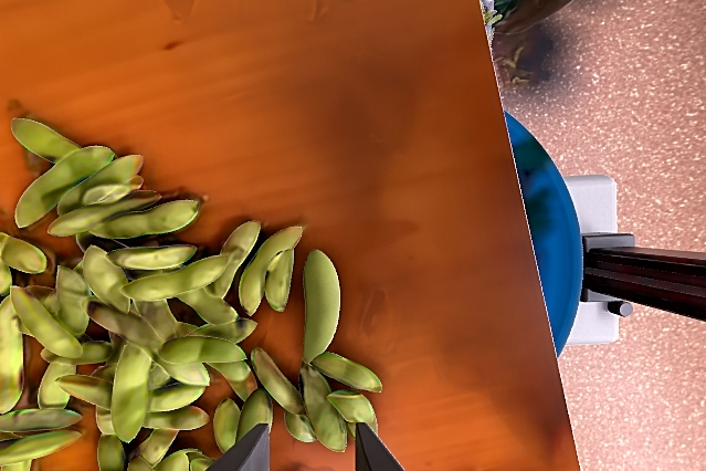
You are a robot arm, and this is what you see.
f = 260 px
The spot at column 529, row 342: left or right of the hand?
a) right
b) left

a) right

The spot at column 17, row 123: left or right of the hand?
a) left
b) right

a) left

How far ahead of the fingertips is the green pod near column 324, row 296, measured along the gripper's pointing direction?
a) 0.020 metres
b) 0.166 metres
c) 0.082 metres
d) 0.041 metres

d) 0.041 metres

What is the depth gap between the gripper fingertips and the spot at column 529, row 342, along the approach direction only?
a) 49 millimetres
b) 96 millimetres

a) 49 millimetres

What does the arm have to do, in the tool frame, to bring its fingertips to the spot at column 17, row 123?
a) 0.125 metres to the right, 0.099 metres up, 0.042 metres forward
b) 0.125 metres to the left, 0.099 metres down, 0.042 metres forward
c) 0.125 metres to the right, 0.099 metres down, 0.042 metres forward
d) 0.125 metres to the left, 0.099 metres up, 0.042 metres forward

d) 0.125 metres to the left, 0.099 metres up, 0.042 metres forward

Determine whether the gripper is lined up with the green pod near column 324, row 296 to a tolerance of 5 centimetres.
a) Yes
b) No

a) Yes

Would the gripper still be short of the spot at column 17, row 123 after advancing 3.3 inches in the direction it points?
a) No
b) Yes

a) No

